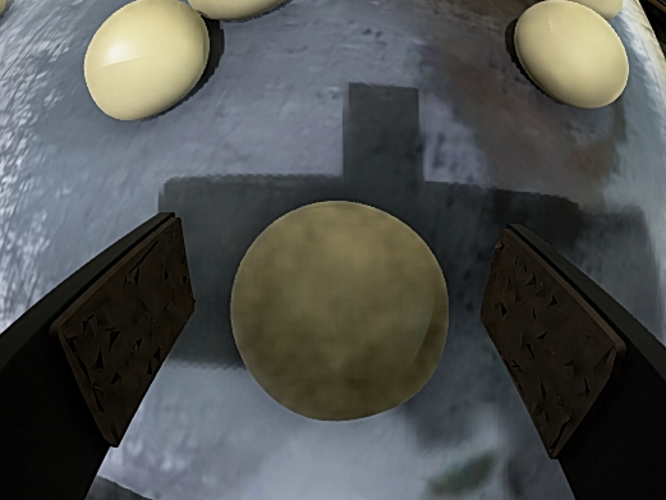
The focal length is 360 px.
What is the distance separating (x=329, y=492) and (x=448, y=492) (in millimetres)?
39

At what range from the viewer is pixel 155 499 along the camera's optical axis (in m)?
0.094

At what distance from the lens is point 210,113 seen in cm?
13.5

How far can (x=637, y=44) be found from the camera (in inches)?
6.29

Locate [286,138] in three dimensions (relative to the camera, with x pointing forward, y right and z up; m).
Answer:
(0.130, -0.017, 0.041)

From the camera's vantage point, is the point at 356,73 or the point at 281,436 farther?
the point at 356,73

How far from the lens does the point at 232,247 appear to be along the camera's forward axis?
0.119 meters

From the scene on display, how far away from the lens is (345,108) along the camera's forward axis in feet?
0.440

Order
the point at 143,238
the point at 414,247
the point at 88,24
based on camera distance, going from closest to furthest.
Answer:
the point at 143,238, the point at 414,247, the point at 88,24

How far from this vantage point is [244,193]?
0.407 feet

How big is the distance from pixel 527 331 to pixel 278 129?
0.109 meters

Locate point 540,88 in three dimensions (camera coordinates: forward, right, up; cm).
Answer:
(14.0, 9.6, 7.8)

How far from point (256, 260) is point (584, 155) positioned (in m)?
0.144

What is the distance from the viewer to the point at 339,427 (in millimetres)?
102

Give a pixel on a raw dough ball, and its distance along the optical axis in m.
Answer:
(338, 296), 0.074 m

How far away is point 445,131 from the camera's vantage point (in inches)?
5.17

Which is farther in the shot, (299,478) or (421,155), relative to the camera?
(421,155)

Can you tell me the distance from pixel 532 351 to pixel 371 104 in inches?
4.32
